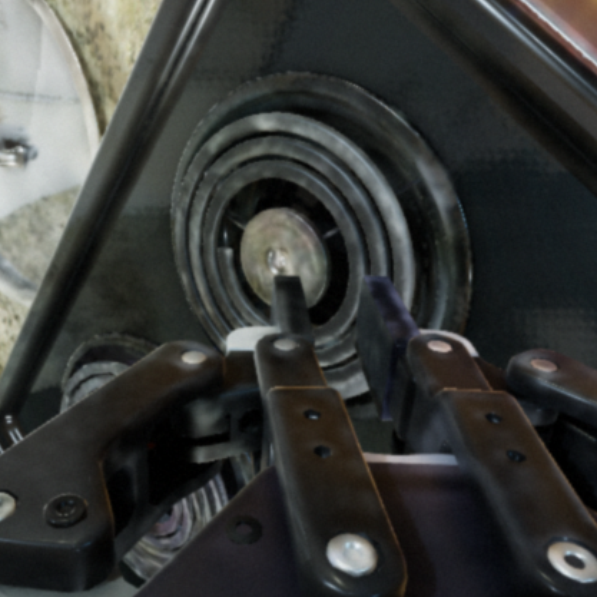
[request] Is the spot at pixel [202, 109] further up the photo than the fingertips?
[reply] yes
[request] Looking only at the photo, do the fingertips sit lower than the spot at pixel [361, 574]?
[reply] no
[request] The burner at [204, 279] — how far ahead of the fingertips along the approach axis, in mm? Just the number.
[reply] 177
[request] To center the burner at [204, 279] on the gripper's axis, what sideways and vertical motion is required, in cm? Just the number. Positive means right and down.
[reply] (-4.4, 6.6)
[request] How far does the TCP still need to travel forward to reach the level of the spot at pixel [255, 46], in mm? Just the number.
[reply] 180
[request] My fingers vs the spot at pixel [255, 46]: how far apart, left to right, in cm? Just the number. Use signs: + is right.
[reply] -1.6
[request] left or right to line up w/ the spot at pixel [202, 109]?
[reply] left
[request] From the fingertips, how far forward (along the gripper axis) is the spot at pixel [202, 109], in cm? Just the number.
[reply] 20.3
